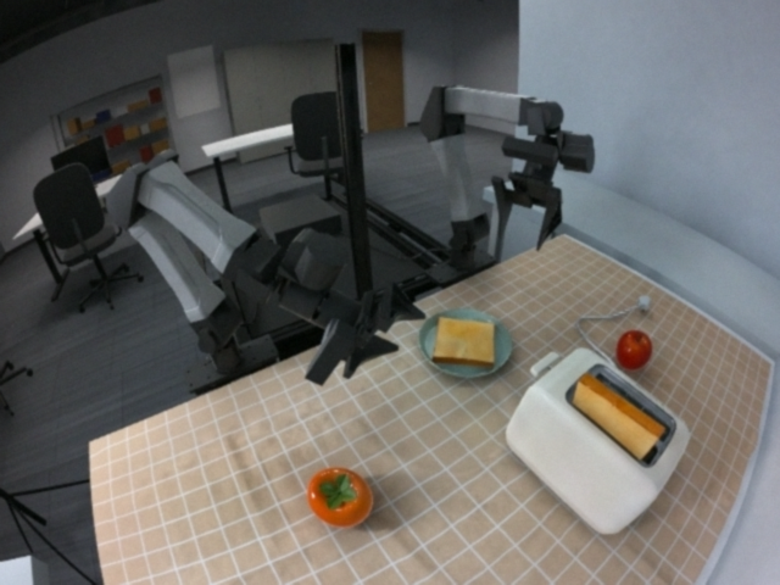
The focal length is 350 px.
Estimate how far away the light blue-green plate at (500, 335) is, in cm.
69.2
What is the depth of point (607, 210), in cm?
115.0
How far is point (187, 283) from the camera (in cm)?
49.7
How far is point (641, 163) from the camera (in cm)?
115.5
